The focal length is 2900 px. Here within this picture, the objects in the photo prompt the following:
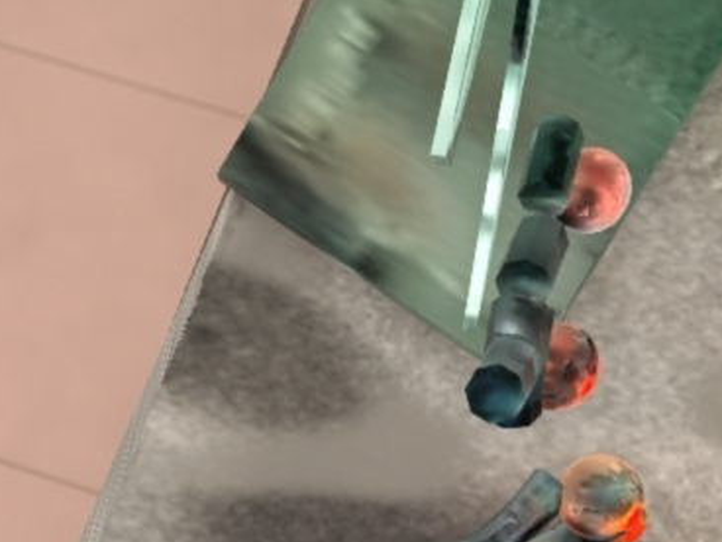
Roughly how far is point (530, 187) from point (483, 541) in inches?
5.29

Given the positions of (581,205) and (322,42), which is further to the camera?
(322,42)

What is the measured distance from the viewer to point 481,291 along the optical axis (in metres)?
1.13

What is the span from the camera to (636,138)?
3.861 ft

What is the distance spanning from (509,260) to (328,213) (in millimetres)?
120

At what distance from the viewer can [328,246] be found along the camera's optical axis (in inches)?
45.99

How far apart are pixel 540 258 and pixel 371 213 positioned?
4.53 inches

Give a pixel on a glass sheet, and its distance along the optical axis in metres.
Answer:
(556, 99), 1.187 metres

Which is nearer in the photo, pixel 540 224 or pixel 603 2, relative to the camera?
pixel 540 224

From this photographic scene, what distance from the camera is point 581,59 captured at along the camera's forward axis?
1.19m

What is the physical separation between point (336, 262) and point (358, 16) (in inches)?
4.31

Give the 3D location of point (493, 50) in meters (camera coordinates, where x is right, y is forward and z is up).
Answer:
(0.054, 1.199, 0.091)

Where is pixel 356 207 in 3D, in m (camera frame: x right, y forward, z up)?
(-0.002, 1.174, 0.026)

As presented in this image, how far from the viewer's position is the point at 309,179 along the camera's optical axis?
118.1 cm

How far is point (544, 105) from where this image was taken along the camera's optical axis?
118.7 cm

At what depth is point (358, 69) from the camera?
120.0 centimetres

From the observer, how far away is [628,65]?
119.1cm
